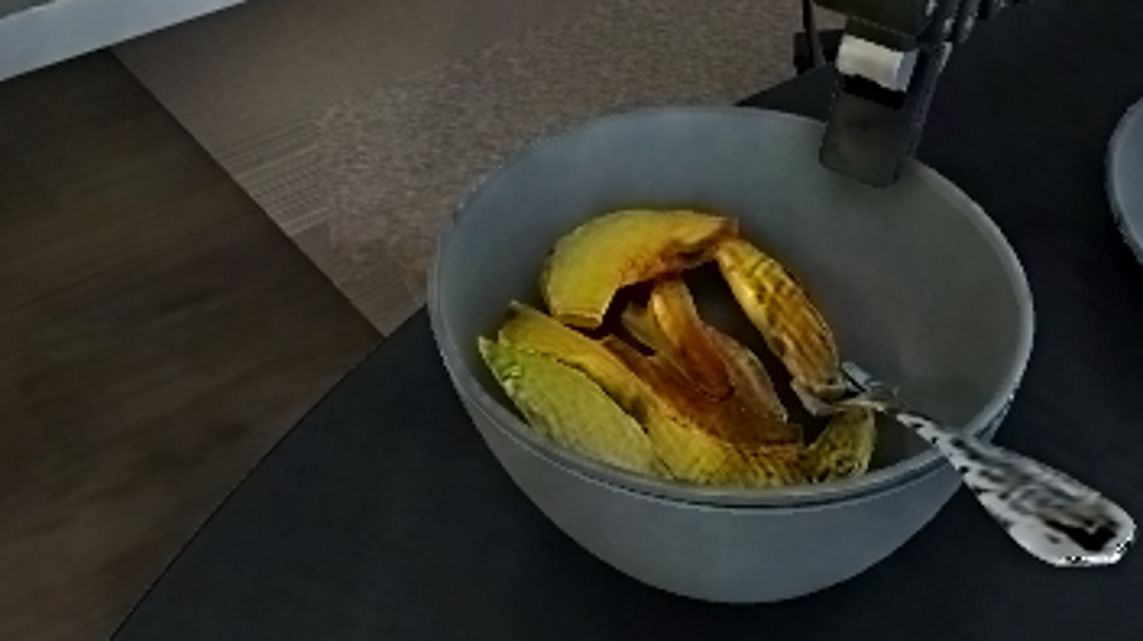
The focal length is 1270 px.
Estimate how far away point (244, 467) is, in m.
1.330
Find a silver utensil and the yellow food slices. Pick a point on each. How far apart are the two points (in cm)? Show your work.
Silver utensil: at (1024, 503), depth: about 22.1 cm
Yellow food slices: at (730, 435), depth: about 30.8 cm
Difference across the image: about 5.1 cm
Depth difference = 30.8 - 22.1 = 8.7 cm
Distance = sqrt(difference across the image^2 + depth difference^2) = sqrt(5.1^2 + 8.7^2) = 10.1 cm
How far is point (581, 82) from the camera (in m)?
1.891
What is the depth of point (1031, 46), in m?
0.522
